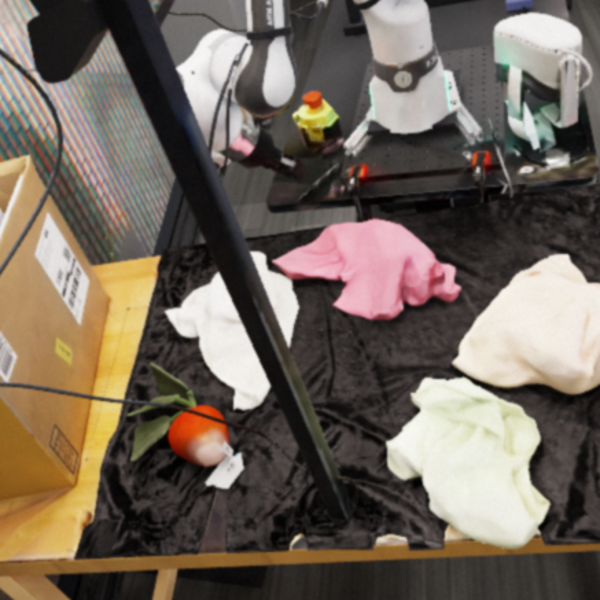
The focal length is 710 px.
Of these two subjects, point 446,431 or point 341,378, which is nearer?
point 446,431

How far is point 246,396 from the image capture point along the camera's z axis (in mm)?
1030

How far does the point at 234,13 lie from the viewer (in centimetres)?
290.1

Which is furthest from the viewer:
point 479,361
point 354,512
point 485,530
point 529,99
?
point 529,99

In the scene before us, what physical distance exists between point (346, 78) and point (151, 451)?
1.033m

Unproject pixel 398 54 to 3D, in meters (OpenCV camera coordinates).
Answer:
(0.177, -0.439, 1.252)

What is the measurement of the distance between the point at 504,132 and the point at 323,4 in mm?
446

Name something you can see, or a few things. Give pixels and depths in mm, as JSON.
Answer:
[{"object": "pale green clothing", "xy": [466, 482], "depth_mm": 819}, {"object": "pink clothing", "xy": [375, 272], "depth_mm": 1097}, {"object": "peach cloth", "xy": [547, 339], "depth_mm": 893}, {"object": "emergency stop button", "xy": [330, 136], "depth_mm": 1423}]

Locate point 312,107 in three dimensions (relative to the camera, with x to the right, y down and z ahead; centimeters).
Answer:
(2.5, -38.7, 141.2)

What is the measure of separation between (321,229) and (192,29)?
2.051m

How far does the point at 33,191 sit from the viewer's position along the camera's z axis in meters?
1.060

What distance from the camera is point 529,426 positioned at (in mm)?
874

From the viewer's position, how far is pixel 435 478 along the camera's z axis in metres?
0.833

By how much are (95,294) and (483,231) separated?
0.664 meters

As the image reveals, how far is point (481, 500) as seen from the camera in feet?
2.632

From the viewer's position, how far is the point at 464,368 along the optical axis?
0.962 metres

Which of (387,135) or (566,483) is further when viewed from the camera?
(387,135)

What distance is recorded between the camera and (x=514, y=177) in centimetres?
125.0
